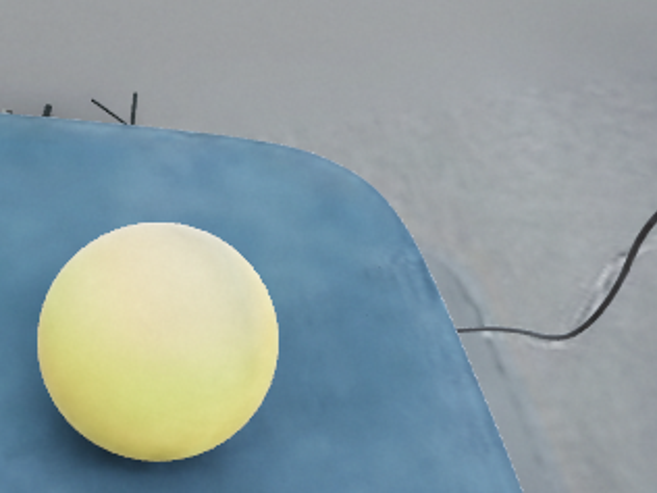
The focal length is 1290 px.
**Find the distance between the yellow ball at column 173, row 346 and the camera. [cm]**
31.0 cm

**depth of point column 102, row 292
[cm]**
31.4 cm

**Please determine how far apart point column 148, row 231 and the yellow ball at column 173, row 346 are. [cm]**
3.4 cm

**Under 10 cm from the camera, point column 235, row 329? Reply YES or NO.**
NO

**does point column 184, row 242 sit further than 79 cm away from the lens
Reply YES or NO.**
NO

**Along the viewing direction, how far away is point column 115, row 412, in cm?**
31.4 cm

